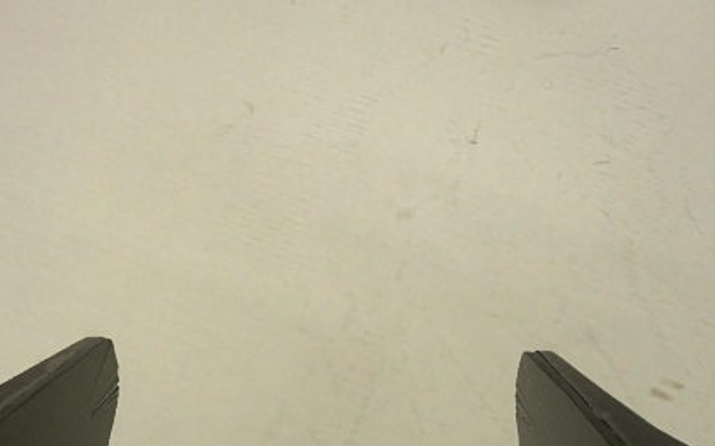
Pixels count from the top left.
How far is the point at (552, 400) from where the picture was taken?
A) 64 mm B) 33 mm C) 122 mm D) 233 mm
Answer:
C) 122 mm
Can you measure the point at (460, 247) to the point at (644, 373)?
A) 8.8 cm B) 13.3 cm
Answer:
A) 8.8 cm
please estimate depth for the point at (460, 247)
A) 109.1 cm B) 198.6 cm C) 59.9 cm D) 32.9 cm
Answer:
D) 32.9 cm
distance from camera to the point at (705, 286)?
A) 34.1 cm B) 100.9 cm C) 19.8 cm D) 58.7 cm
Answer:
A) 34.1 cm
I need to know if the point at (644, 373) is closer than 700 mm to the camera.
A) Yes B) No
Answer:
A) Yes
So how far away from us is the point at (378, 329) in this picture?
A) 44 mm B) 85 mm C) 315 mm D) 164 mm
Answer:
C) 315 mm
